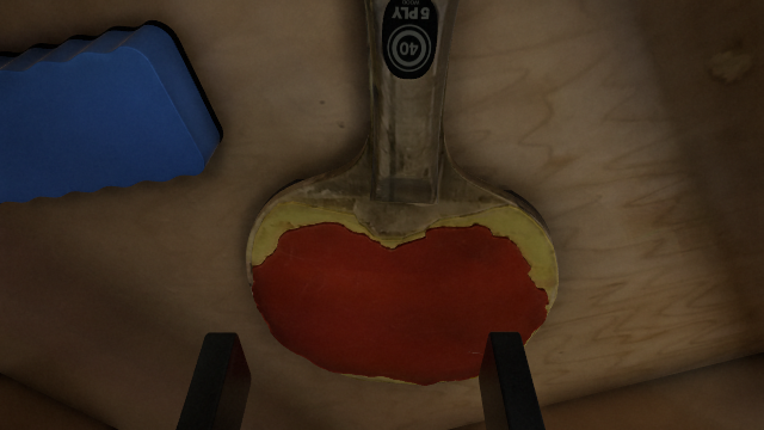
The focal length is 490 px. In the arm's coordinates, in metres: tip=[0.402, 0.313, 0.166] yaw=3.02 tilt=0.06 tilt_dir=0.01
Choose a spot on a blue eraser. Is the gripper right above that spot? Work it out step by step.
Blue eraser: at (67, 135)
Spot straight below the gripper: (382, 172)
Gap right in the picture ≈ -0.115 m
Gap up in the picture ≈ 0.012 m
Picture right, in the arm's axes = (cos(yaw), sin(yaw)) = (cos(3.02), sin(3.02)) = (-0.993, 0.121)
Picture up, in the arm's axes = (-sin(yaw), cos(yaw)) = (-0.121, -0.993)
Move = gap right × picture right + gap up × picture up = -0.115 × (-0.993, 0.121) + 0.012 × (-0.121, -0.993) = (0.113, -0.026) m
Target = tip + move = (0.402, 0.313) + (0.113, -0.026) = (0.515, 0.287) m
Distance to move = √(0.113² + (-0.026)²) = 0.116 m
Lined up (within 0.02 m)? 0.116 ≥ 0.02, so no
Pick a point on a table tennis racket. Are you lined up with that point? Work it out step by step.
Table tennis racket: at (399, 284)
Spot straight below the gripper: (382, 172)
Gap right in the picture ≈ 0.007 m
Gap up in the picture ≈ -0.073 m
Picture right, in the arm's axes = (cos(yaw), sin(yaw)) = (cos(3.02), sin(3.02)) = (-0.993, 0.121)
Picture up, in the arm's axes = (-sin(yaw), cos(yaw)) = (-0.121, -0.993)
Move = gap right × picture right + gap up × picture up = 0.007 × (-0.993, 0.121) + (-0.073) × (-0.121, -0.993) = (0.002, 0.073) m
Target = tip + move = (0.402, 0.313) + (0.002, 0.073) = (0.404, 0.386) m
Distance to move = √(0.002² + 0.073²) = 0.073 m
Lined up (within 0.02 m)? 0.073 ≥ 0.02, so no
